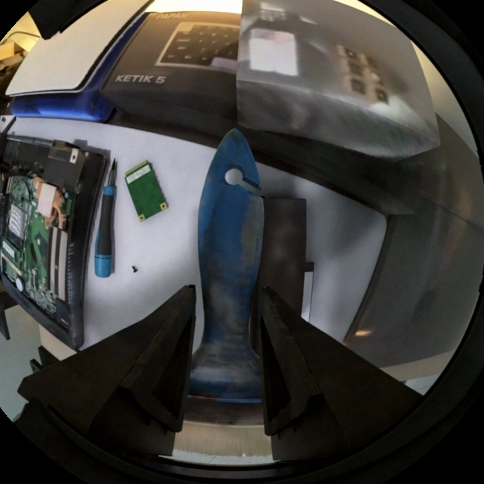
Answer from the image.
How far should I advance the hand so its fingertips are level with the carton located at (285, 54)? about 3.3 centimetres
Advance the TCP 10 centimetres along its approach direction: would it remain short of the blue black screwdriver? nope
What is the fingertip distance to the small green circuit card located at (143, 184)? about 13.4 centimetres
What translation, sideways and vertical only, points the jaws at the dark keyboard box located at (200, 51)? left: 2.6 centimetres; up: 14.9 centimetres
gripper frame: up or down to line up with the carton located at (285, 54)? up
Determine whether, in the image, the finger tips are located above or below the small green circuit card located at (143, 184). below
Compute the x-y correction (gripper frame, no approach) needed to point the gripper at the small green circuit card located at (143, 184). left: 8.1 centimetres; up: 3.2 centimetres
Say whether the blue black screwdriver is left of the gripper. yep
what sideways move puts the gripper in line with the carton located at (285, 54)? right: 2.9 centimetres
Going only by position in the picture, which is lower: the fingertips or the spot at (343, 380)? the spot at (343, 380)
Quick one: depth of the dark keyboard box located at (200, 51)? about 13.0 centimetres
